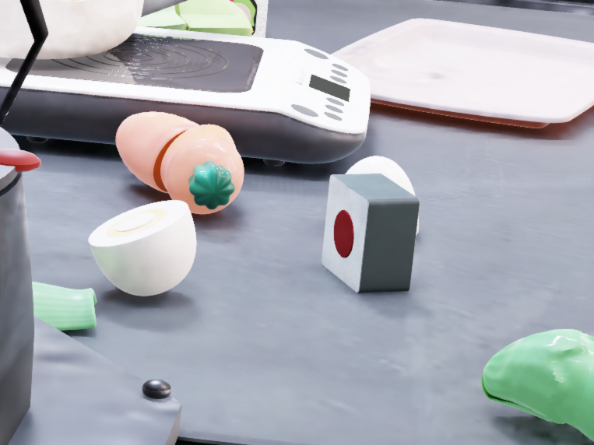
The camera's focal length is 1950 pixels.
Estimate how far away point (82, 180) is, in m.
0.846
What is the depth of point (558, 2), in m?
1.326
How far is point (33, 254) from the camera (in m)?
0.744
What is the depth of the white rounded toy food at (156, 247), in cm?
70.0
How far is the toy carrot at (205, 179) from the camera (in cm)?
79.4
